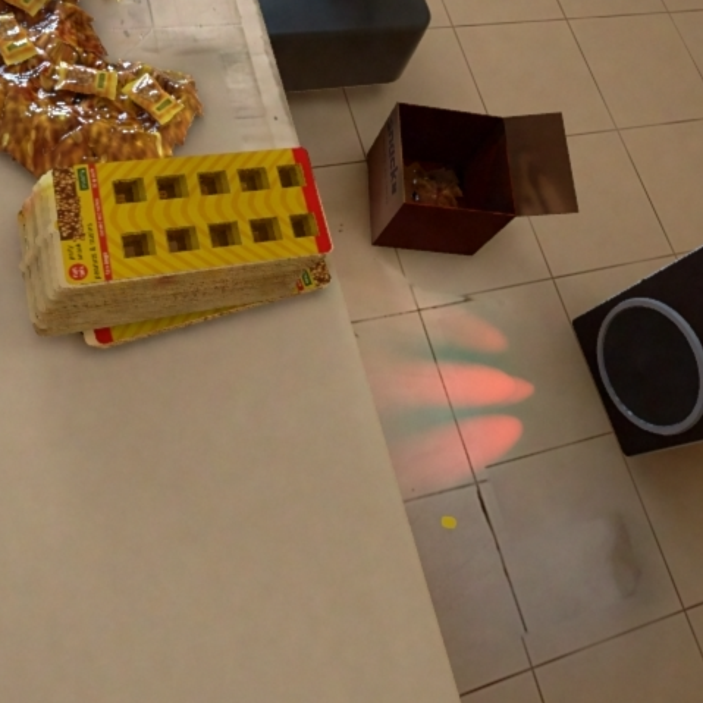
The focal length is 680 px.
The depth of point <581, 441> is 1.92 m.
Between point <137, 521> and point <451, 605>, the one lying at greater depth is point <451, 605>.
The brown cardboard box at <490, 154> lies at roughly 1.89 m from the camera.
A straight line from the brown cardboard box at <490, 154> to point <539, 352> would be 0.57 m long.
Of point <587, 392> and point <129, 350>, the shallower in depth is point <129, 350>.
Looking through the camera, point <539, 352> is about 1.96 m away.
